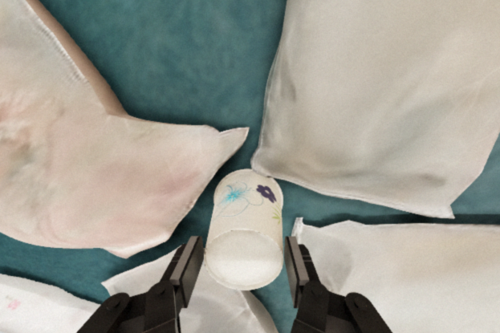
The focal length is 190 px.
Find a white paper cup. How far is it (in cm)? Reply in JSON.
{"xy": [239, 237], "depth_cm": 12.0}
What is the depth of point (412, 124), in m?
0.132
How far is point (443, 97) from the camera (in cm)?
12.6
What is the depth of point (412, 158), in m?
0.147
